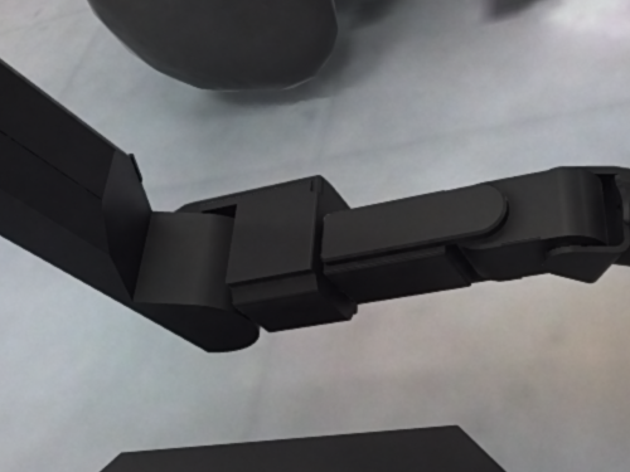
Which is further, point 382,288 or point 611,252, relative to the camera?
point 382,288

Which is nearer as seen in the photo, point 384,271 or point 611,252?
point 611,252

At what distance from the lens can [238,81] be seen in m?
1.908

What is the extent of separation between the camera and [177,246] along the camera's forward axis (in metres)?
0.719

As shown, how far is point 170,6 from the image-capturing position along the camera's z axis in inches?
68.68

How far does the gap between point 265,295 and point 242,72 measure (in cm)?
126.0

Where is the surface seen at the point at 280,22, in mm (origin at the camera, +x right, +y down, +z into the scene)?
(-72, -451, 1784)

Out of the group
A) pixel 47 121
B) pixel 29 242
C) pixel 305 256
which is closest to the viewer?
pixel 47 121

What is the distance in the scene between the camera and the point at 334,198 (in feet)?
2.345

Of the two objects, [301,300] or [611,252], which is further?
[301,300]

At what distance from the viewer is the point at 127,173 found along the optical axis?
65.9 cm

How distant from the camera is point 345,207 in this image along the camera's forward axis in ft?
2.405

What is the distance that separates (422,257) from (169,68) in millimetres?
1422

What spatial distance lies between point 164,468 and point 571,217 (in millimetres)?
748

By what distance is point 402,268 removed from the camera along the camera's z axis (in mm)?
643

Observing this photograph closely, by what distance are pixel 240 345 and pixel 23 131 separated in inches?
11.25

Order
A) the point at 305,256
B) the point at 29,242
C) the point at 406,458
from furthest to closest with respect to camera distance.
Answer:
the point at 406,458 > the point at 305,256 > the point at 29,242

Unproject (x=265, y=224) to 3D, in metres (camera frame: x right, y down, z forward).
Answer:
(-0.040, -0.009, 0.697)

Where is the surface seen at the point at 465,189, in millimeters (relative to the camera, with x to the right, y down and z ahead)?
(112, -35, 624)

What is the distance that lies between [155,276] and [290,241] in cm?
11.6

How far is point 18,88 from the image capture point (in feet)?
1.832

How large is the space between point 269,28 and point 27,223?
1265mm

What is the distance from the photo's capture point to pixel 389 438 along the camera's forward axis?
1.021 metres
